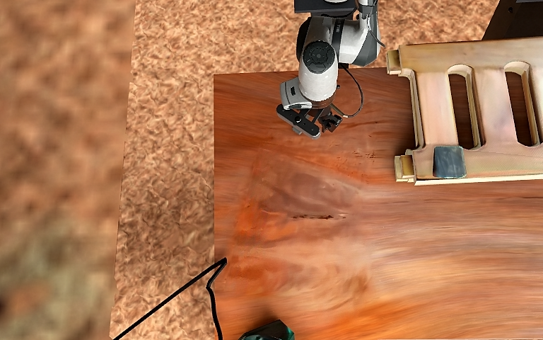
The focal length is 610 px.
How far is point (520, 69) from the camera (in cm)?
168.1
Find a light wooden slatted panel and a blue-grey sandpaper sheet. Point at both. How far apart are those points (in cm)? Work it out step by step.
Light wooden slatted panel: pixel (497, 112), depth ≈ 159.5 cm
Blue-grey sandpaper sheet: pixel (449, 161), depth ≈ 155.3 cm
Gap across the image ≈ 18.8 cm
Depth gap = 159.5 − 155.3 = 4.2 cm
Straight-line distance = √(gap across the image² + depth gap²) = √(18.8² + 4.2²) = 19.3 cm
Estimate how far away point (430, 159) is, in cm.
156.4
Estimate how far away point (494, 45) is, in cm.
166.2
